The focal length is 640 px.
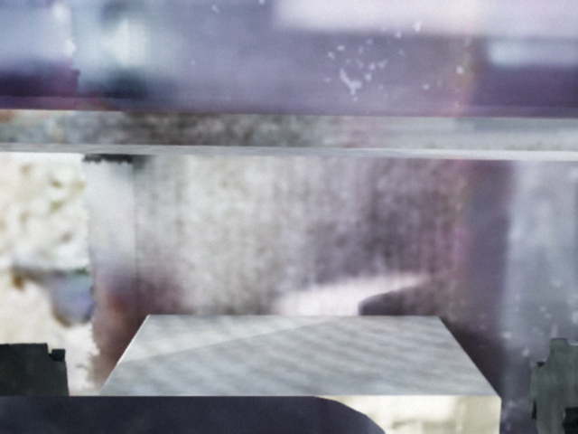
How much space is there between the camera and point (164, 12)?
0.141 metres

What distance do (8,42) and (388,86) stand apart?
0.085 metres

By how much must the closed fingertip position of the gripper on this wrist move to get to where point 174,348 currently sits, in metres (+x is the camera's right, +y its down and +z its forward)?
(-0.026, -0.003, 0.016)

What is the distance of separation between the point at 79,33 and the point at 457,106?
3.43 inches

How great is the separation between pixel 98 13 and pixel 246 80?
35 mm

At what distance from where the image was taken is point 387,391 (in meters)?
0.111

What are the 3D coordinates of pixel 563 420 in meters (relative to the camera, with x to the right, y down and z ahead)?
(0.044, 0.032, 0.102)

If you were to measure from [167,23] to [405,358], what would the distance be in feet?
0.288

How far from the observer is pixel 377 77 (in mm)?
144

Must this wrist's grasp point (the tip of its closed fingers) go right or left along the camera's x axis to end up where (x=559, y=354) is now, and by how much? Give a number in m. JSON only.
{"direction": "right", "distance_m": 0.041}

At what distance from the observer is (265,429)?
32 millimetres

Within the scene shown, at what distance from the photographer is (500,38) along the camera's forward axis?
143 mm

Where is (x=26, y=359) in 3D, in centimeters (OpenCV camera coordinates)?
(-3.9, 2.1, 9.5)

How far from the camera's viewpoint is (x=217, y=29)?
0.141 metres

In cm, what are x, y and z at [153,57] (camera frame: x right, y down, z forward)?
(-3.0, -3.6, 14.2)

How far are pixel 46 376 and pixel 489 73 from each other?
4.34 inches

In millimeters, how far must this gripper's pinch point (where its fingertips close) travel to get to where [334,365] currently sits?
10

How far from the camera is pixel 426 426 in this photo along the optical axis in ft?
0.362

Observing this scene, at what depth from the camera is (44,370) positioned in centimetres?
10.2

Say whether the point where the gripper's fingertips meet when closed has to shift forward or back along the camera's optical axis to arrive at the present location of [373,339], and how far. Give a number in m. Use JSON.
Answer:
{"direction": "forward", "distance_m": 0.022}

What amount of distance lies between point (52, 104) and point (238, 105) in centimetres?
4.4

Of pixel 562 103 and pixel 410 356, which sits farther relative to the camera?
pixel 562 103

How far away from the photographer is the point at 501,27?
14.2cm
